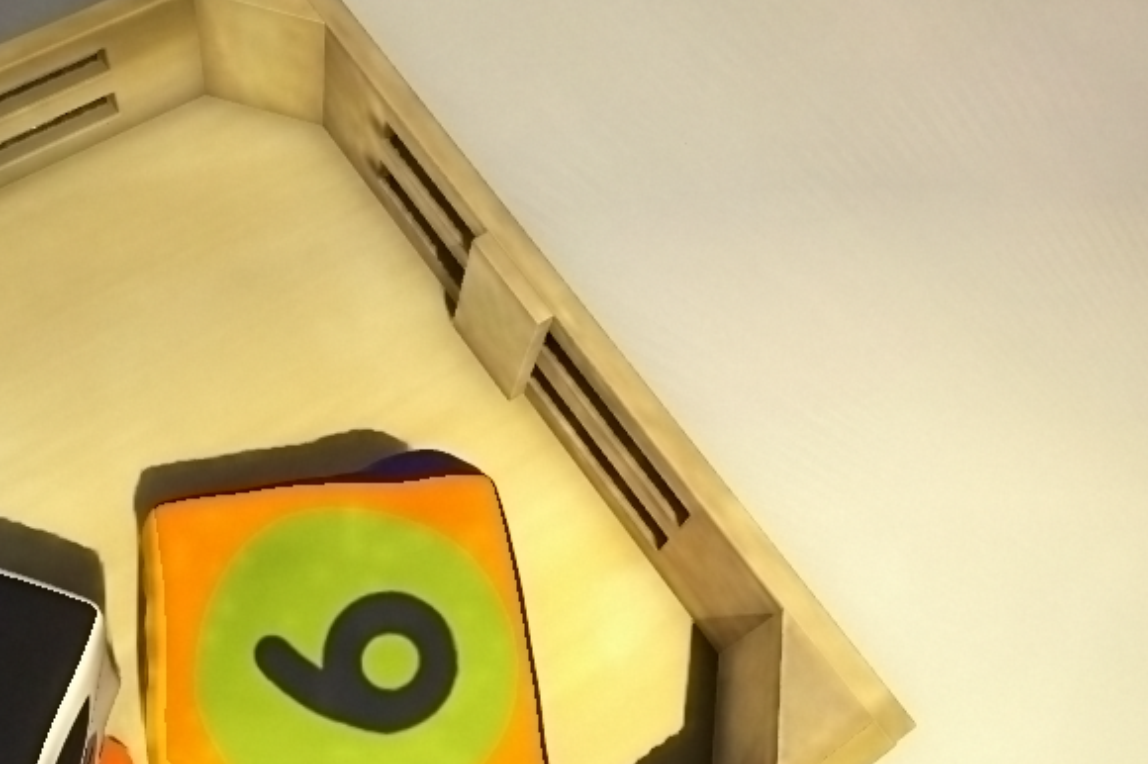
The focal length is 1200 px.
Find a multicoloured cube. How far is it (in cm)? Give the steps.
Pixel: (331, 624)
Opposite edges: (144, 697), (530, 643)
Apparent span = √((530 − 144)² + (697 − 643)²) = 390 px
Physical span ≈ 7.8 cm
Depth = focal length × physical span / apparent span = 1200 × 7.8 / 390 = 24.0 cm
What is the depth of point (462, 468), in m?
0.26
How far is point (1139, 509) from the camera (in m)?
0.35
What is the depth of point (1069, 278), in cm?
38.9
